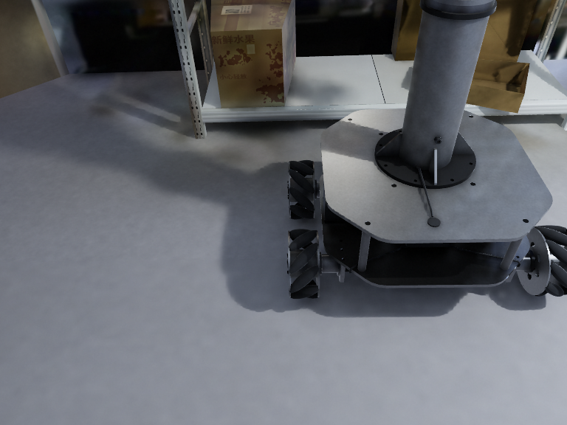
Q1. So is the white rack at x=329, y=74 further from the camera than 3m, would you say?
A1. Nope.

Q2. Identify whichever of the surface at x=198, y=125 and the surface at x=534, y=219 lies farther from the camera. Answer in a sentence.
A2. When the surface at x=198, y=125 and the surface at x=534, y=219 are compared by camera distance, the farther is the surface at x=198, y=125.

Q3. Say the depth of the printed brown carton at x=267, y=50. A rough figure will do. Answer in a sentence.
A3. The printed brown carton at x=267, y=50 appears at a camera distance of 1.6m.

